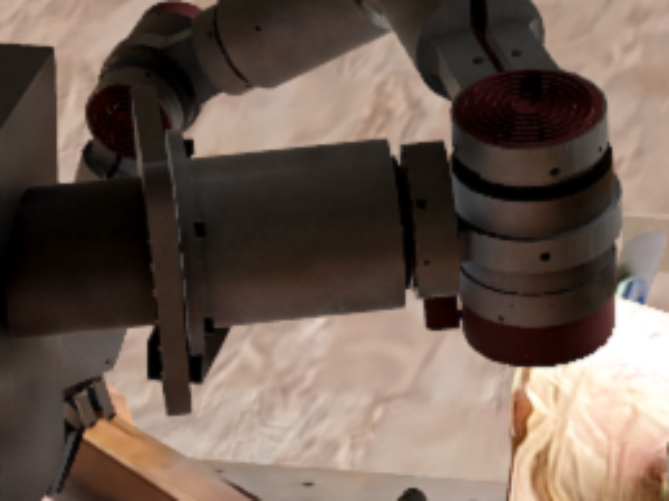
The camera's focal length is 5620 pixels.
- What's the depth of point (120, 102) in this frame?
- 3.70 meters, roughly.
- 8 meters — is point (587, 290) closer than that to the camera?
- Yes
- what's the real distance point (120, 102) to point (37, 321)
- Estimated: 0.40 meters.
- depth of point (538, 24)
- 3.42 meters or so.
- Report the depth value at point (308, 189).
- 3.31 meters or so.
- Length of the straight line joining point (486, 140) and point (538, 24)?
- Best guess: 0.14 meters.
